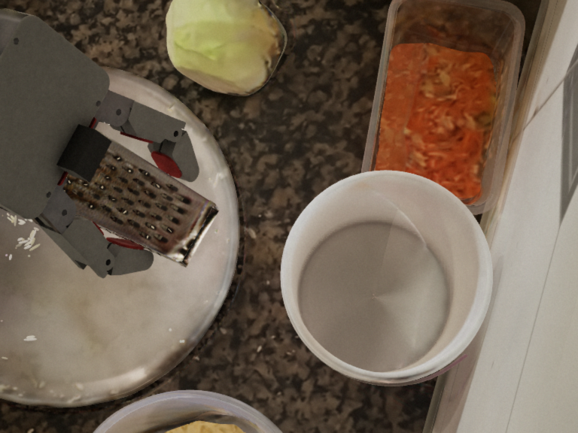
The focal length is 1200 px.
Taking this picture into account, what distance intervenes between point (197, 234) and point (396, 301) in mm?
211

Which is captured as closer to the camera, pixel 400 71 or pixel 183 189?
pixel 183 189

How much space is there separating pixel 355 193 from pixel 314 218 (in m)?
0.045

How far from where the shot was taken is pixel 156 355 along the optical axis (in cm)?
119.2

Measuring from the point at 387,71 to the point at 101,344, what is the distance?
398mm

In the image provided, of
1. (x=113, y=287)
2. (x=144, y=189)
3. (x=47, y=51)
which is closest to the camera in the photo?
(x=47, y=51)

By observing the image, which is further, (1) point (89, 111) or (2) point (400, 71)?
(2) point (400, 71)

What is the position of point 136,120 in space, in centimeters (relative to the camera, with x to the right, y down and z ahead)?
(-13.7, -8.6, 107.7)

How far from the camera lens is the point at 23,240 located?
47.70 inches

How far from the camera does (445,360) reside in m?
1.010

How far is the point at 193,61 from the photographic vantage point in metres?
1.175

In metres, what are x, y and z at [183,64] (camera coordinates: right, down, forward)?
(-0.104, -0.149, 1.178)

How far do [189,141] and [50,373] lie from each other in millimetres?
273

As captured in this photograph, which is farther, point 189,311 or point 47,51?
point 189,311

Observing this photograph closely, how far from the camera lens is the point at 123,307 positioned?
120.2cm

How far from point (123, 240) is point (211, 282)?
0.364 feet

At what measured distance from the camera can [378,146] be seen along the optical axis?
1223 millimetres

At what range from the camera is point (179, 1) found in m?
1.187

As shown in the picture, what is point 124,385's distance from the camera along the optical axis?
118.0cm

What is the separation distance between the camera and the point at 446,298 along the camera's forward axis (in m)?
1.205

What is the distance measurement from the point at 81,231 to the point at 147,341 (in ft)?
0.590

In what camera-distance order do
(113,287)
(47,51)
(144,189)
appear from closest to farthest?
(47,51) → (144,189) → (113,287)

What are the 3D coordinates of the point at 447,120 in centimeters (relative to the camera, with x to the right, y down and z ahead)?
(15.9, -9.6, 120.4)
